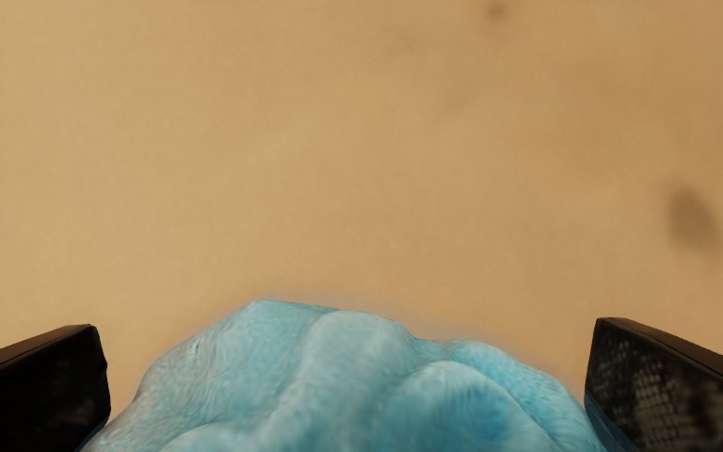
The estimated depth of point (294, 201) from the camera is 14 centimetres.
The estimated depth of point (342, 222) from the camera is 14 centimetres.
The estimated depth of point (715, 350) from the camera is 14 centimetres.
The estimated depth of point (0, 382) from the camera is 6 centimetres.
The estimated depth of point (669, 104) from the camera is 15 centimetres.
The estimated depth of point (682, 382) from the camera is 6 centimetres.
